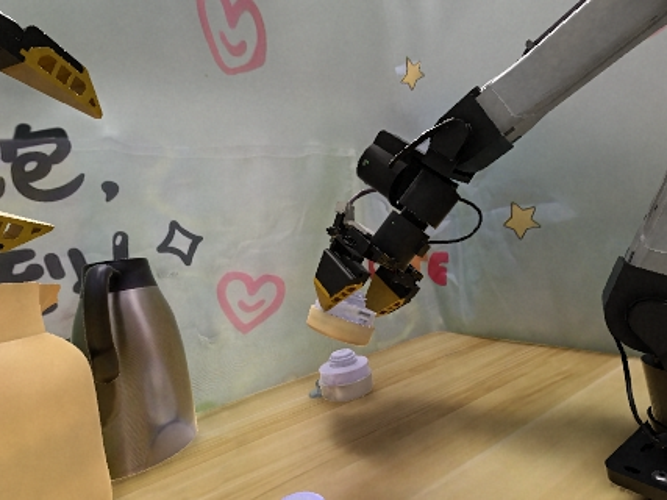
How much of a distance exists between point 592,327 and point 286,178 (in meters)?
0.57

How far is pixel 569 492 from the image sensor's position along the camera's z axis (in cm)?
24.7

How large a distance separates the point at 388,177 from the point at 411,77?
484mm

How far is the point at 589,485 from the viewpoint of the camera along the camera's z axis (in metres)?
0.25

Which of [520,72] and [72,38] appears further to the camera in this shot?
[72,38]

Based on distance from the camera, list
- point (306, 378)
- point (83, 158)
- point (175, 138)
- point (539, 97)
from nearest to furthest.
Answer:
point (539, 97) < point (83, 158) < point (175, 138) < point (306, 378)

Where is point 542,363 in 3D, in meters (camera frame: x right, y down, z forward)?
(0.320, 0.173, 0.492)

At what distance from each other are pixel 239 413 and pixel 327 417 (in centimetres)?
16.4

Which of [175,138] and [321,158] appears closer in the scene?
[175,138]

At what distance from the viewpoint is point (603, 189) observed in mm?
437

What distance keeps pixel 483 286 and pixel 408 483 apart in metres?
0.43

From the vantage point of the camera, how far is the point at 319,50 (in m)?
0.72

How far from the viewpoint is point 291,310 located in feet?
2.11

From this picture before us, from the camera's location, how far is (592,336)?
0.50m

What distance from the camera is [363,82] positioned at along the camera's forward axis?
0.76m

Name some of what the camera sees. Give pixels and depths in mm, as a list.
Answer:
- round lid (350, 378): 500 mm

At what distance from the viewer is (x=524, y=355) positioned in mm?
538

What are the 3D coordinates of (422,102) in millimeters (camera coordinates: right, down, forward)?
(201, -331, 737)
